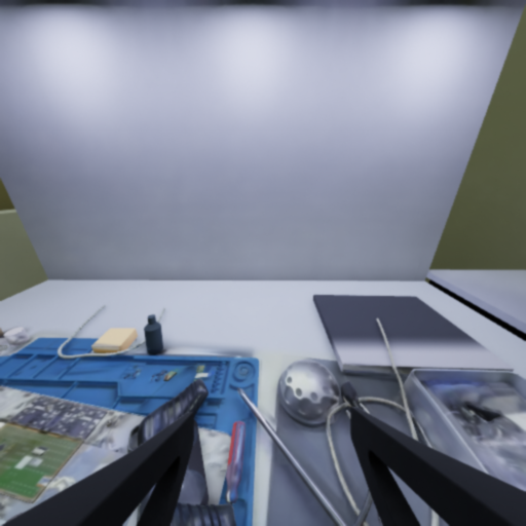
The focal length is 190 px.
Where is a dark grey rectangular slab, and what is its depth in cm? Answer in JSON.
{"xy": [410, 330], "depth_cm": 36.8}
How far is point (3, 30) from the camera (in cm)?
38.3
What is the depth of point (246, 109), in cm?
43.1
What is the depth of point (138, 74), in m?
0.409
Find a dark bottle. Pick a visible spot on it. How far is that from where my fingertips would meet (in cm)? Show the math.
Where the fingertips would meet: pixel (271, 423), depth ≈ 8.7 cm
Dark bottle: pixel (153, 342), depth ≈ 32.7 cm
Forward = object depth − fingertip depth = 32.7 − 8.7 = 24.0 cm
Right of the fingertips ≈ -19.1 cm
Down from the fingertips ≈ 6.3 cm
Total distance = √(forward² + right² + down²) = √(24.0² + (-19.1)² + 6.3²) = 31.3 cm
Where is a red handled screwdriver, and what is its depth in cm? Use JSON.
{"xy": [237, 451], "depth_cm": 19.8}
